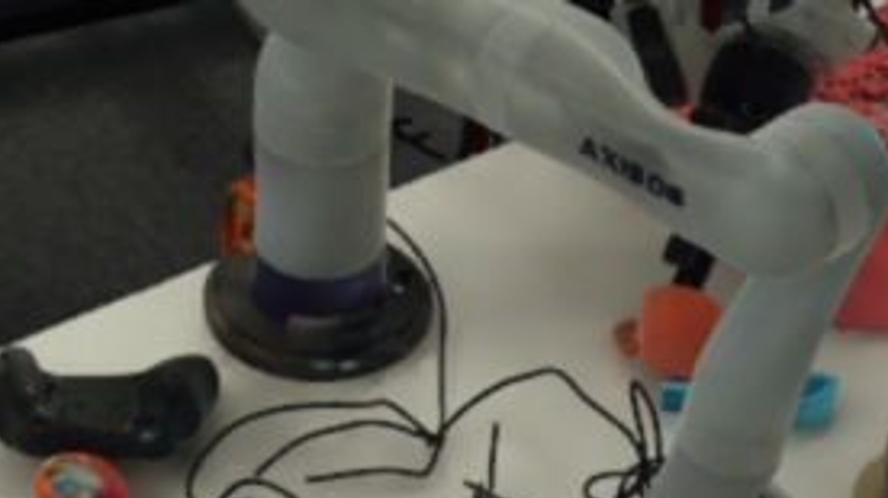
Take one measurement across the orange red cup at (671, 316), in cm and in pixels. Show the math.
Real span: about 6.1 cm
Opposite edges: (646, 363), (688, 286)
Span in pixels = sqrt((688 - 646)^2 + (363 - 286)^2) = 88 px
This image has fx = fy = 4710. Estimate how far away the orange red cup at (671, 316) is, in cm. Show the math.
Distance from the camera = focal length * real span / span in pixels = 4710 * 6.1 / 88 = 326.5 cm
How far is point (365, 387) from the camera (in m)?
3.249
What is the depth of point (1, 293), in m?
4.474
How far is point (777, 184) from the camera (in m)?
2.804
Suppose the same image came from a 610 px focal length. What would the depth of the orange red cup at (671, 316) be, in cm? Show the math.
Distance from the camera = focal length * real span / span in pixels = 610 * 6.1 / 88 = 42.3 cm
